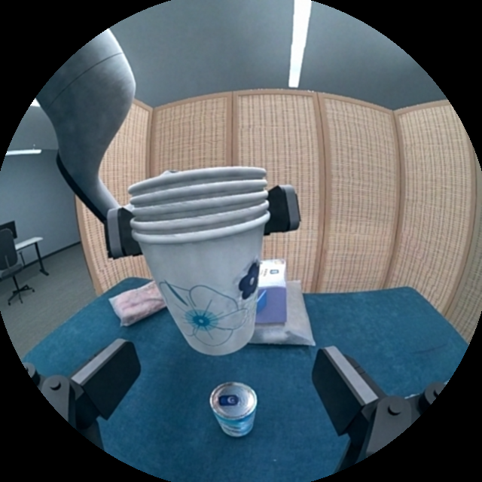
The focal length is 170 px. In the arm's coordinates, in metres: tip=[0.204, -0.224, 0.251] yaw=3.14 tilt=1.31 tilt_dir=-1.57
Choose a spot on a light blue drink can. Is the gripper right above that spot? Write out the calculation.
Light blue drink can: pixel (236, 422)
Spot straight below the gripper: (238, 440)
Error right in the picture ≈ 0.001 m
Error up in the picture ≈ 0.007 m
Picture right, in the arm's axes = (cos(yaw), sin(yaw)) = (cos(3.14), sin(3.14)) = (-1.000, 0.002)
Picture up, in the arm's axes = (-sin(yaw), cos(yaw)) = (-0.002, -1.000)
Move = error right × picture right + error up × picture up = 0.001 × (-1.000, 0.002) + 0.007 × (-0.002, -1.000) = (-0.001, -0.007) m
Goal = tip + move = (0.204, -0.224) + (-0.001, -0.007) = (0.203, -0.231) m
Distance to move = √((-0.001)² + (-0.007)²) = 0.007 m
Lined up (within 0.02 m)? 0.007 < 0.02, so yes
